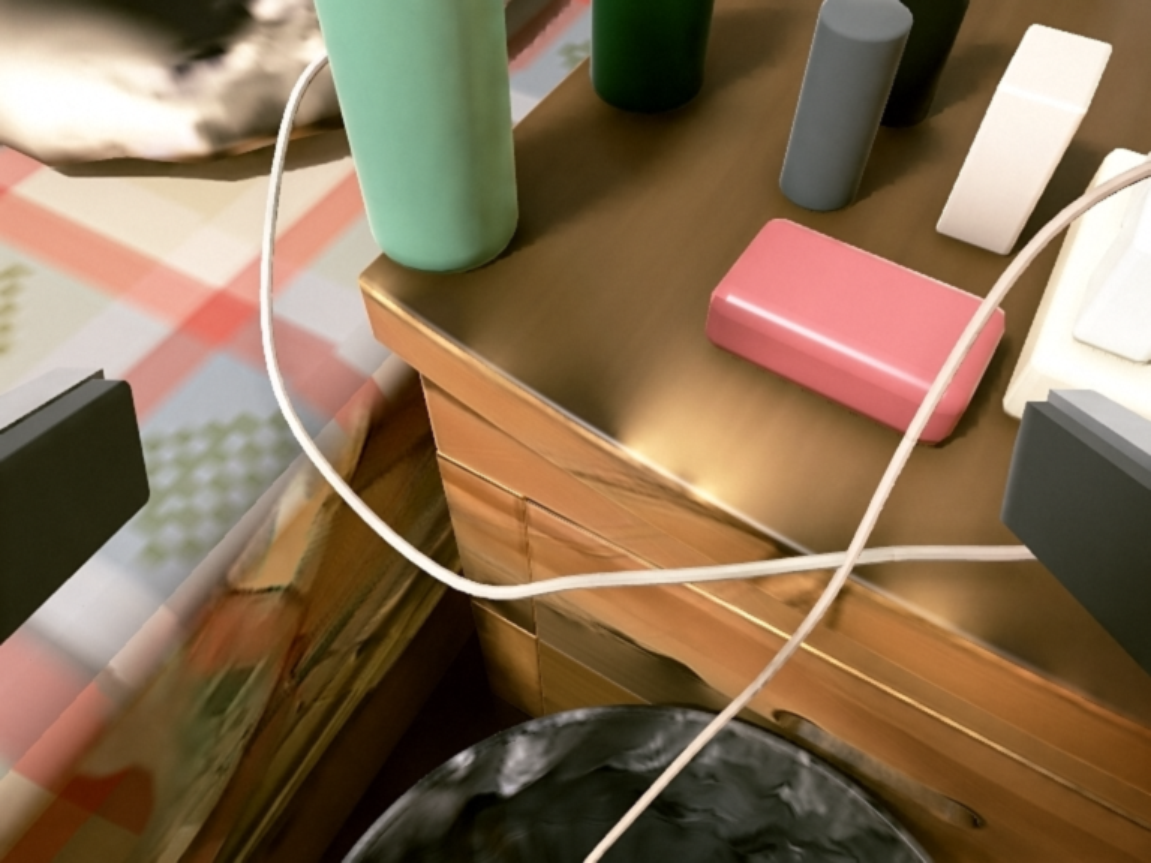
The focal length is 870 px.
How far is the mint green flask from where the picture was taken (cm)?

About 25.6 cm.

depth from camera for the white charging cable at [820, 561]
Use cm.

About 22.2 cm.

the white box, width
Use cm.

About 2.5 cm.

